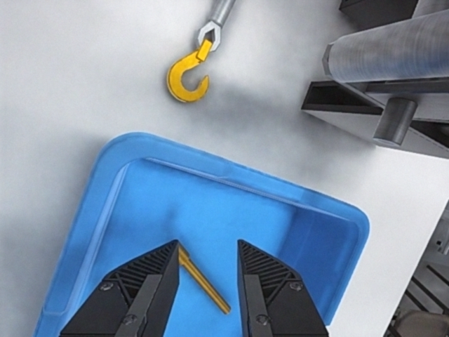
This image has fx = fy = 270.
Along the gripper's own axes, the pin @ [191, 269] is offset from the fingertips by 0.9 inches to the left, 2.2 inches down and 3.9 inches forward.
To point right at the spot at [1, 221], I need to shift 6.3 inches to the left and 0.3 inches up.
With the gripper as reference, the spot at [350, 247] sits to the right.
Along the camera's viewing axis, the spot at [350, 247] is 9.9 inches out.
Relative to where the gripper currently aims, the spot at [11, 317] lies 6.6 inches to the left and 3.1 inches down.
The remaining forward travel before the fingers are even with the spot at [11, 317] is 2.4 inches.
